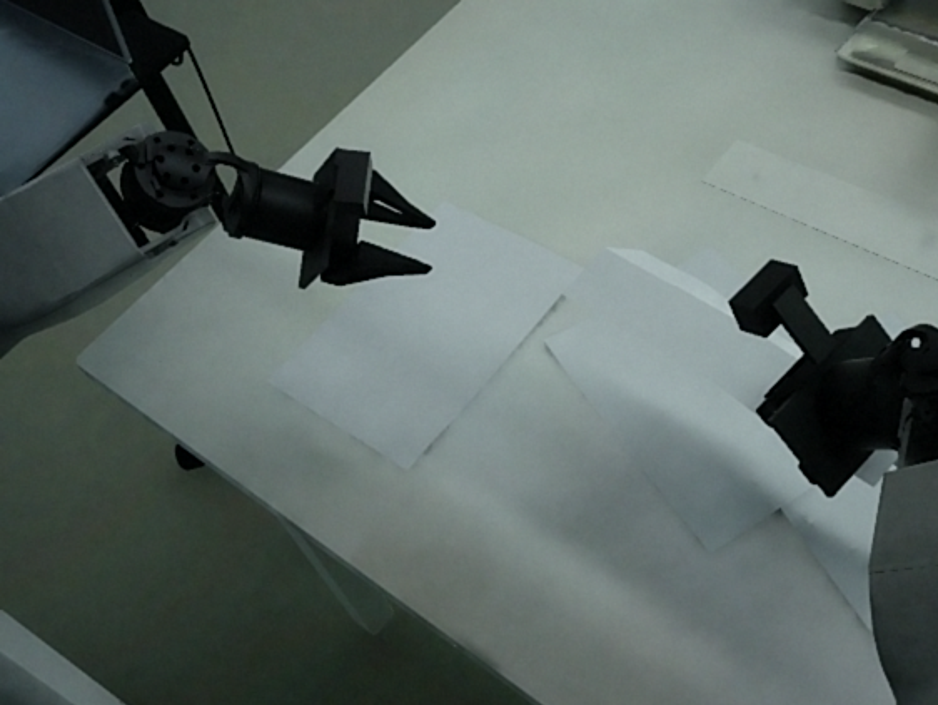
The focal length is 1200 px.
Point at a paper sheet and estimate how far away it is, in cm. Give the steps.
Position in the image: (459, 323)
Endpoints: (336, 425), (511, 232)
Apparent size = √((511 − 336)² + (425 − 232)²) = 261 px
Actual size ≈ 29.5 cm
Distance from the camera = focal length × actual size ÷ apparent size = 1200 × 29.5 ÷ 261 = 135.6 cm
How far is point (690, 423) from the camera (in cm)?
116.0
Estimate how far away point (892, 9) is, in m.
1.411
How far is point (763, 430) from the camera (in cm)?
113.8
